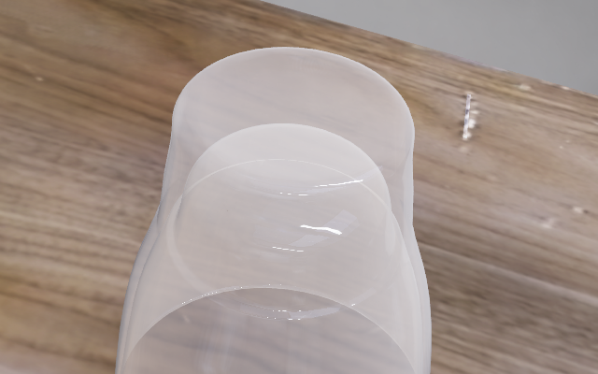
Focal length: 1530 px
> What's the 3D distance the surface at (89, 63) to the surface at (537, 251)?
about 18 cm
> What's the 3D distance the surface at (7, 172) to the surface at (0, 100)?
about 4 cm
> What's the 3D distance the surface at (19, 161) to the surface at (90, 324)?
about 8 cm
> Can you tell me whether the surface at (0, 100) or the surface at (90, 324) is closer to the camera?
the surface at (90, 324)
